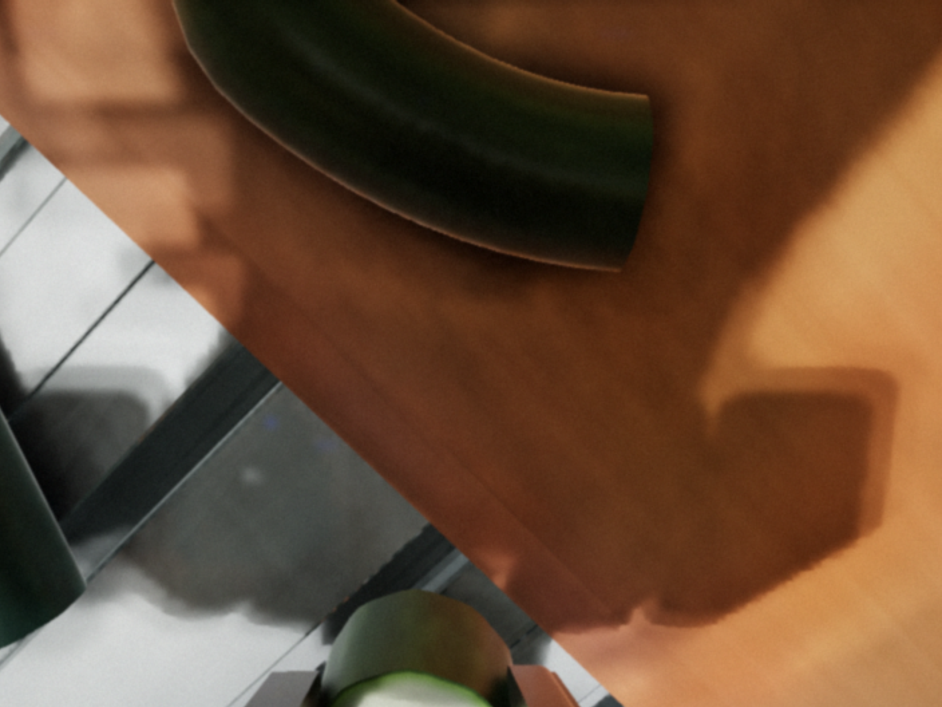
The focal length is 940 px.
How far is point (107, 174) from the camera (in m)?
0.140
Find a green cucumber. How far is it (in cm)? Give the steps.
Location: (588, 158)
Edges: (180, 27), (644, 202)
Apparent span = sqrt((644 - 180)^2 + (202 - 27)^2) = 496 px
True span: about 6.1 cm
Distance = focal length * true span / apparent span = 940 * 6.1 / 496 = 11.6 cm
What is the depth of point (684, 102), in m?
0.135
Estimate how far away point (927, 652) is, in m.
0.164
